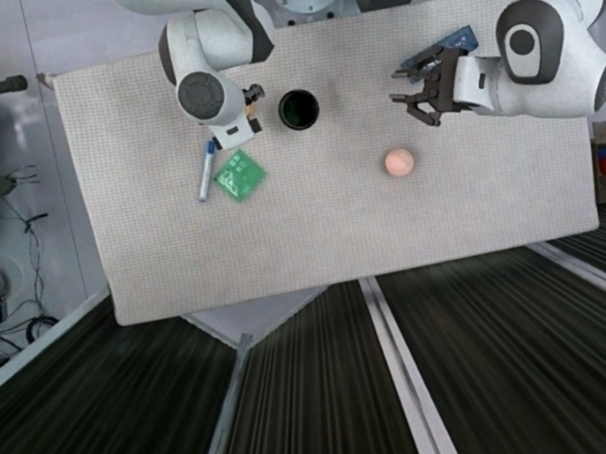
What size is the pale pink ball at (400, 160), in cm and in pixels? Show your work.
Real size ≈ 6.0 cm
Edge pixels: (389, 172), (409, 152)
Size in the image = √((409 − 389)² + (172 − 152)²) = 28 px
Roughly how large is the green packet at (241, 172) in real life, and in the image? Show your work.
Real size ≈ 9.6 cm
Edge pixels: (225, 192), (253, 160)
Size in the image = √((253 − 225)² + (192 − 160)²) = 43 px
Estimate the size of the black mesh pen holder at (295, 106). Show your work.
Real size ≈ 8.6 cm
Edge pixels: (299, 89), (299, 130)
Size in the image = 130 − 89 = 41 px
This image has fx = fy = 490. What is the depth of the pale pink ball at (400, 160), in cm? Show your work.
Distance from the camera = focal length × real size / size in the image = 490 × 6.0 / 28 = 105.0 cm
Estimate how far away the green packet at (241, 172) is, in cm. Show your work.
Distance from the camera = focal length × real size / size in the image = 490 × 9.6 / 43 = 109.4 cm
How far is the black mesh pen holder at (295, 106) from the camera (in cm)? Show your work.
Distance from the camera = focal length × real size / size in the image = 490 × 8.6 / 41 = 102.8 cm
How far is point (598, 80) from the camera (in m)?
0.600
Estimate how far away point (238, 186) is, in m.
1.117
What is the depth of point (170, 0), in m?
0.567
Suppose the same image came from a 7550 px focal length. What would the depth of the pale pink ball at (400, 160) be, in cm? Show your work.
Distance from the camera = focal length × real size / size in the image = 7550 × 6.0 / 28 = 1617.9 cm
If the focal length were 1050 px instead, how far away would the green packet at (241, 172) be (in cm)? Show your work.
Distance from the camera = focal length × real size / size in the image = 1050 × 9.6 / 43 = 234.4 cm
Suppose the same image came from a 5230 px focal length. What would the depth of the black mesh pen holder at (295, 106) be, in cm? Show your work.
Distance from the camera = focal length × real size / size in the image = 5230 × 8.6 / 41 = 1097.0 cm
